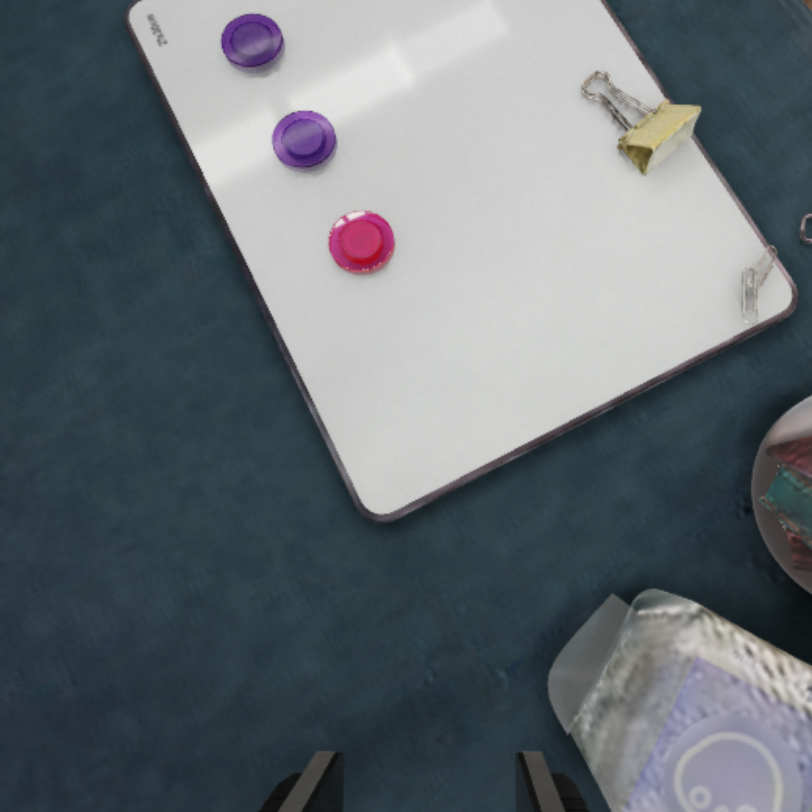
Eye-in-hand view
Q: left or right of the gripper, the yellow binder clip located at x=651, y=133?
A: right
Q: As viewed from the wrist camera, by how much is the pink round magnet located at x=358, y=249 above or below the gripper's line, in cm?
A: up 19.4
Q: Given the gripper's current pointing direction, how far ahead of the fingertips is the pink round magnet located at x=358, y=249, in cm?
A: 5.9
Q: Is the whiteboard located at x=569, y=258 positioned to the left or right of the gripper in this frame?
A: right
